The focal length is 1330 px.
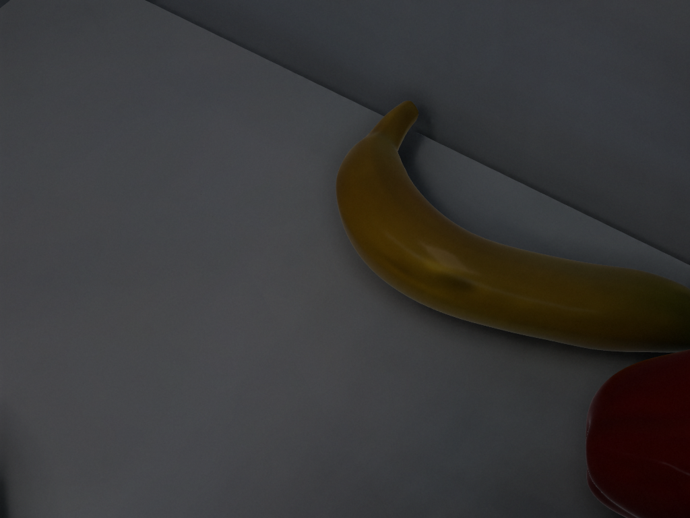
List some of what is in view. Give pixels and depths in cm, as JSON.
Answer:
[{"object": "yellow banana", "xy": [377, 187], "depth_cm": 57.0}]

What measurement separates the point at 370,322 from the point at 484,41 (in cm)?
13.1

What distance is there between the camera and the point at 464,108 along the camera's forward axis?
2.032 feet

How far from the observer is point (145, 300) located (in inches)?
23.26

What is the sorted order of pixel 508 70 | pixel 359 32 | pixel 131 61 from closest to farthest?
pixel 508 70, pixel 359 32, pixel 131 61

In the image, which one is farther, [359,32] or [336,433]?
[359,32]

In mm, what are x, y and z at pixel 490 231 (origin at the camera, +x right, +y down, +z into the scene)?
(66, -12, 602)

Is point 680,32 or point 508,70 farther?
point 508,70

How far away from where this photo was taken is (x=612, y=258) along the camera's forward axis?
58.9 centimetres

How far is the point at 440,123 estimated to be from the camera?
0.639m

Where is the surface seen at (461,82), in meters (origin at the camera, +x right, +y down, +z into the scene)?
(0.053, -0.080, 0.608)

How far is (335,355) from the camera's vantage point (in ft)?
1.859

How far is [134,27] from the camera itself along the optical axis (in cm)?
70.0

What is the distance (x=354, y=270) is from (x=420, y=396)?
2.83 inches

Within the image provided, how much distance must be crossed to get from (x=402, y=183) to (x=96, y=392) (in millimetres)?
157

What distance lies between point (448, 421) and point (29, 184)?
9.33 inches

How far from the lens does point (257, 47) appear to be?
692 millimetres

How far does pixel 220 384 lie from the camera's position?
1.842 feet
